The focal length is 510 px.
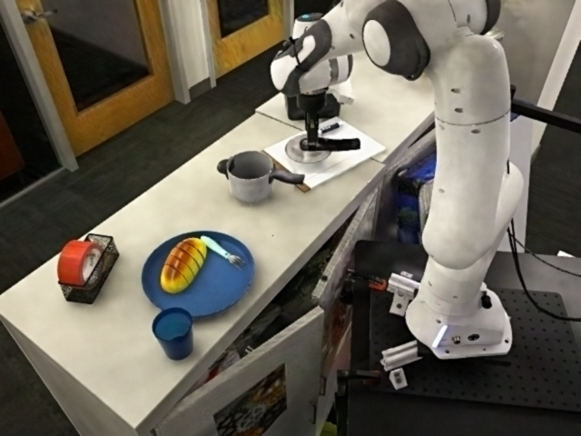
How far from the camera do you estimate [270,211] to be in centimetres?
130.1

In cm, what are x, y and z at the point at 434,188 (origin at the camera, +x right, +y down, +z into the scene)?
(23.9, -4.9, 85.1)

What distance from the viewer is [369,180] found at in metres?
1.385

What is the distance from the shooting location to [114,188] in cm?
299.2

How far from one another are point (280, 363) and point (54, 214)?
2.139 m

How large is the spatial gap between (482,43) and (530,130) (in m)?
1.208

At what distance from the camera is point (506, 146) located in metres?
0.781

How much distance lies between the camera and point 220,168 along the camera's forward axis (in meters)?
1.306

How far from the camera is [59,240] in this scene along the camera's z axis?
106.03 inches

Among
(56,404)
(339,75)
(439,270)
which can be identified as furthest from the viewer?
(56,404)

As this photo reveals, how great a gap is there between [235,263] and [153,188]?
361 mm

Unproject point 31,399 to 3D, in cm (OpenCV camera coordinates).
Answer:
(-104.1, 72.8, 205.7)

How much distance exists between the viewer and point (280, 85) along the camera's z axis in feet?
3.654

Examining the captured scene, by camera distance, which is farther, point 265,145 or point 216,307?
point 265,145

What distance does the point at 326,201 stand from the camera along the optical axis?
1326 mm

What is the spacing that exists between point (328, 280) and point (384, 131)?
0.564 metres

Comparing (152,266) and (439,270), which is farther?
(152,266)
